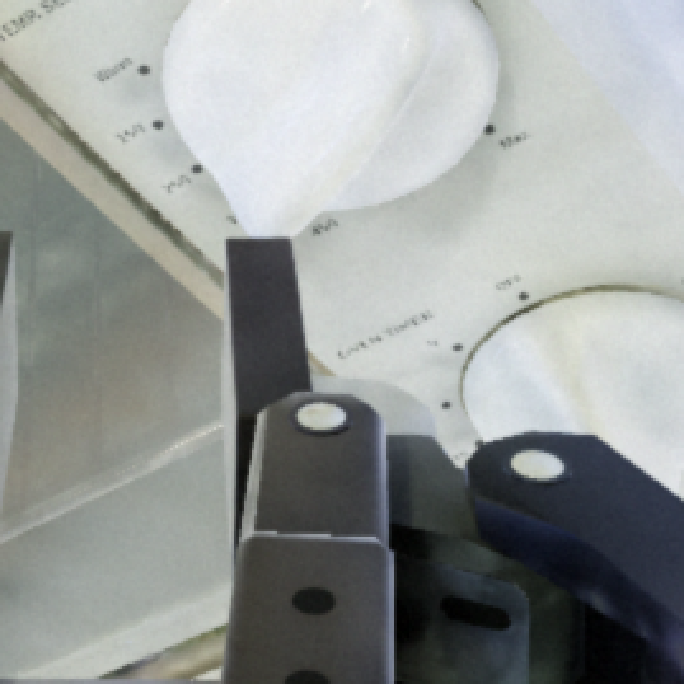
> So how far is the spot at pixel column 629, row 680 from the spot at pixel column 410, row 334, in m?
Just about 0.109 meters.
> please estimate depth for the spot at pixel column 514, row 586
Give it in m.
0.156 meters or so.
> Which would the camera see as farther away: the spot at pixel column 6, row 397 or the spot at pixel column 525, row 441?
My answer is the spot at pixel column 6, row 397.
